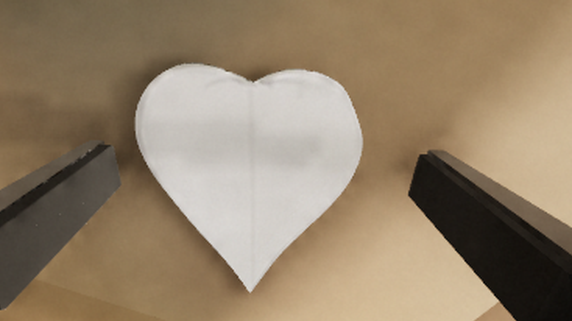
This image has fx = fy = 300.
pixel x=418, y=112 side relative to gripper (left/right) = right
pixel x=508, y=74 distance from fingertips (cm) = 6.7
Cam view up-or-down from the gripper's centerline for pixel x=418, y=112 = up
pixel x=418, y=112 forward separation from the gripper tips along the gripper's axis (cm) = 0.9
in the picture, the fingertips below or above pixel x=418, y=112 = below
